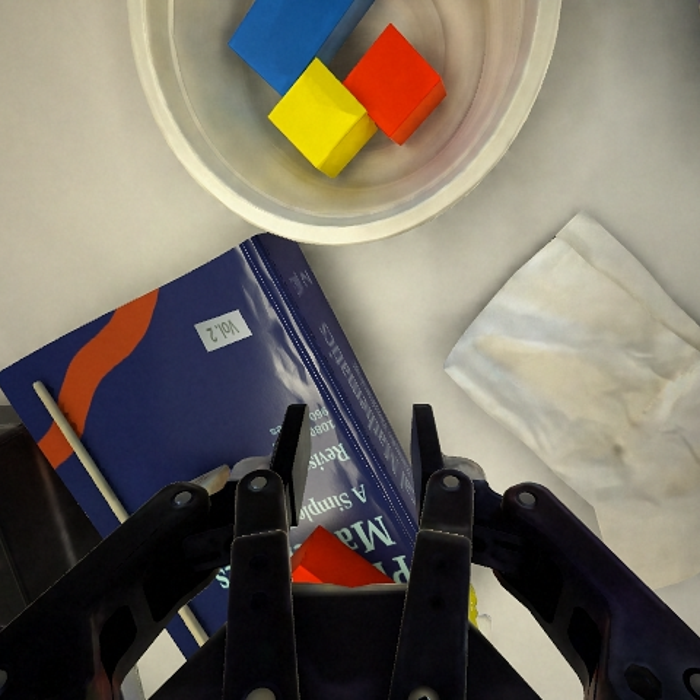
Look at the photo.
the yellow block at (331, 115) observed depth = 195 millimetres
hand lateral shift for the white napkin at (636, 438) = right by 135 millimetres
side shift to align with the red cube at (394, 82) = right by 13 millimetres
the wooden skewer at (117, 503) side relative to gripper (left/right) = left
